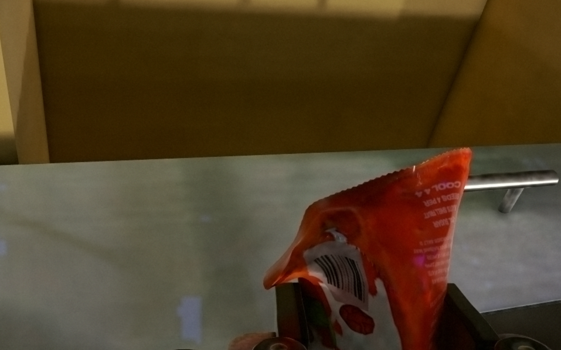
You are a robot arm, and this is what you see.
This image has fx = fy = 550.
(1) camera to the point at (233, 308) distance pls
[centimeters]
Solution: Close to 27.5 cm.
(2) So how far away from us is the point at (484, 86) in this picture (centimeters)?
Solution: Roughly 72.0 cm from the viewpoint.
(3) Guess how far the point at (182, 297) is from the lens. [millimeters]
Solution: Around 275 mm.
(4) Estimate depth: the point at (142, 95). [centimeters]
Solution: Maybe 65.3 cm.
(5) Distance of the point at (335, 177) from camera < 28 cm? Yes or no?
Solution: no
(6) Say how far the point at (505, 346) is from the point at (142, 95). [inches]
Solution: I get 23.1 in.
